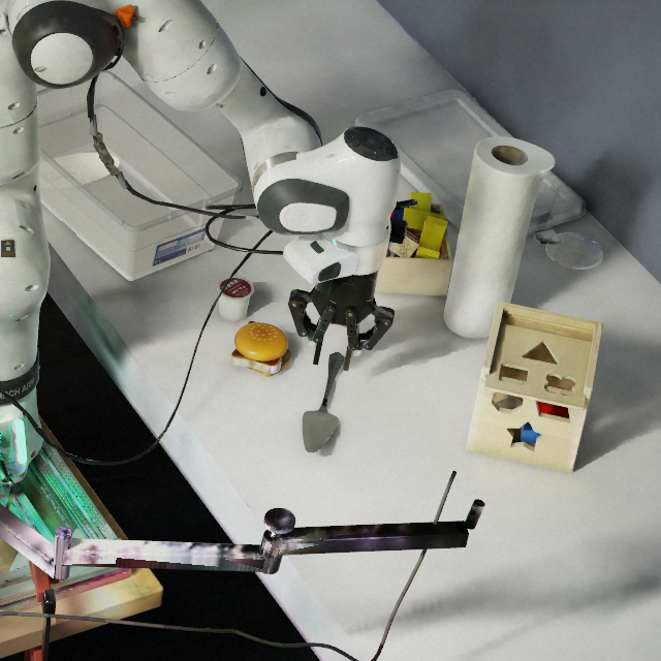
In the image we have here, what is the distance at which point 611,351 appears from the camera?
3429 mm

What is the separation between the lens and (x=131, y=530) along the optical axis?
14.965 feet

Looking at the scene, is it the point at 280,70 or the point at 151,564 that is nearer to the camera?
the point at 151,564

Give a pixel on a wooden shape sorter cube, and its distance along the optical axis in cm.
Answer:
(521, 340), 321.7 cm

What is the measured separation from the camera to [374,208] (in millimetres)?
3052

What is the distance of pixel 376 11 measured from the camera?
13.193 ft

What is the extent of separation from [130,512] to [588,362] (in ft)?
5.204

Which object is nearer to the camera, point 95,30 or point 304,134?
point 95,30

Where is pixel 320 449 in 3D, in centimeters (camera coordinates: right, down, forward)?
(-1.3, 15.2, 320.8)

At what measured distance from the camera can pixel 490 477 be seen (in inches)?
126.17

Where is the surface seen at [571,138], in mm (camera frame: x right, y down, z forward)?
(351, -279, 3660)

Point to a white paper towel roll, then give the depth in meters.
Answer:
(467,310), 3.386 meters

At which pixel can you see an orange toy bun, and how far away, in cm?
[272,337], 330.7 cm

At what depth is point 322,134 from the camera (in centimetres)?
374.3

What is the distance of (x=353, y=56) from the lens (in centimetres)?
391.5

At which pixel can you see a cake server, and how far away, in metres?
(314, 433), 3.208 metres

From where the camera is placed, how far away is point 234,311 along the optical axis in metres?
3.368

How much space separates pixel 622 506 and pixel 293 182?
60.3cm

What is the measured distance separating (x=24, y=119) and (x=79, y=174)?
27.12 inches

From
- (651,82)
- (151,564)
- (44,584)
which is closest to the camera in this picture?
(151,564)

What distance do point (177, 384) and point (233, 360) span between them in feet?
0.272
